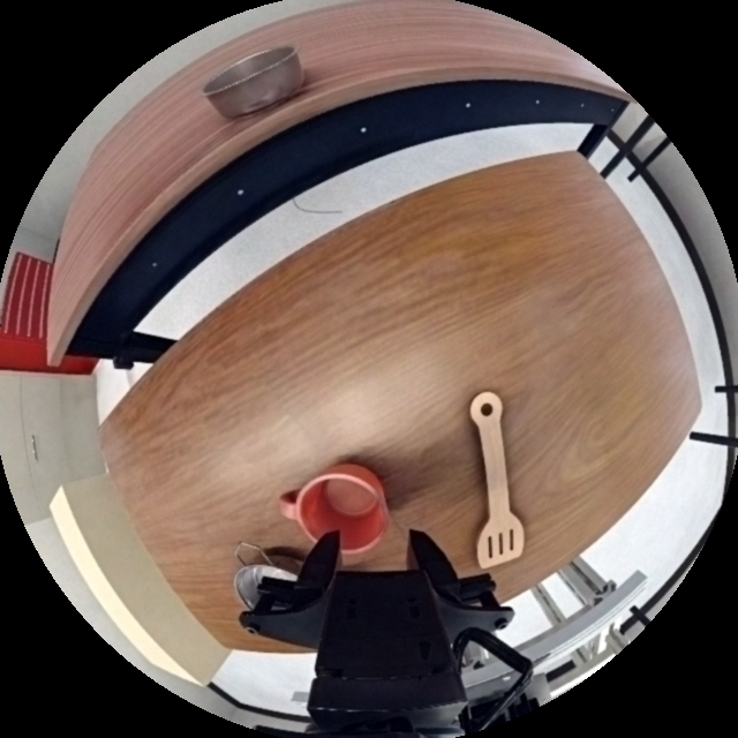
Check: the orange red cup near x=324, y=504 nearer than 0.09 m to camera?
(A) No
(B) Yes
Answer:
A
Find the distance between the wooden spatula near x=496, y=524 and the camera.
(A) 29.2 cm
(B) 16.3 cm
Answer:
B
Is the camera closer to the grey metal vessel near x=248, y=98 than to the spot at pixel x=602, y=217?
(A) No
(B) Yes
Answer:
B
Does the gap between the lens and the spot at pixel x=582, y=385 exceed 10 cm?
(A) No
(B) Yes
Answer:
B
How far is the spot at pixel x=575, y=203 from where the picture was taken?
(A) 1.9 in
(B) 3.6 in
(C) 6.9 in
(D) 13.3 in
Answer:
C
